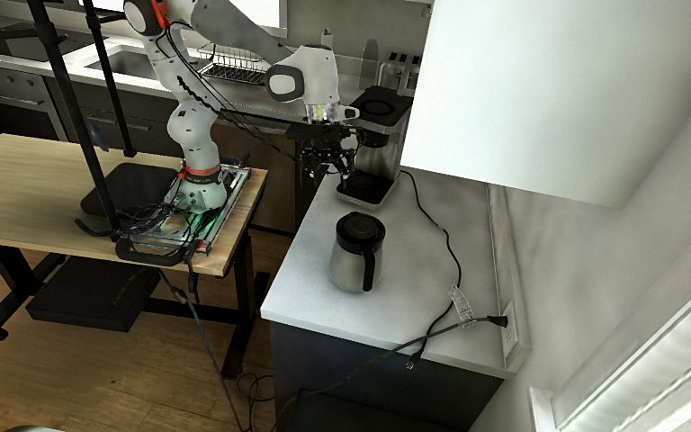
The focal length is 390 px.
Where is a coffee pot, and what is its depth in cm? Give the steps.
Location: (360, 270)
Edge pixels: (350, 290), (366, 214)
Size in pixels = sqrt((366 - 350)**2 + (290 - 214)**2) = 78 px
Actual size ~ 21.5 cm
Distance from the camera = focal length * actual size / size in pixels = 390 * 21.5 / 78 = 107.5 cm
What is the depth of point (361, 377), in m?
1.15
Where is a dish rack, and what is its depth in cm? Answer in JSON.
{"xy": [223, 71], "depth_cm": 217.3}
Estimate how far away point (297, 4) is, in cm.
223.4
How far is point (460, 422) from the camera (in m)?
1.19
